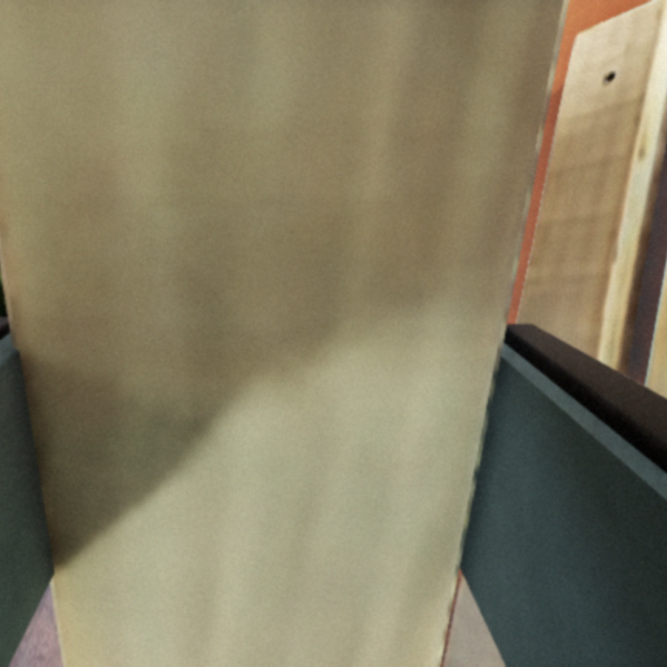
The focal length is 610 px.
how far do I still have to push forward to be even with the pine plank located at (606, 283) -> Around 6.4 inches.
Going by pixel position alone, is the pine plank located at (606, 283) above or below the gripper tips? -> Above.
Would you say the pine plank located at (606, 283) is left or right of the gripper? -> Right.
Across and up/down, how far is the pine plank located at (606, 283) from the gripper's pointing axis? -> Right by 5.1 inches; down by 0.6 inches.
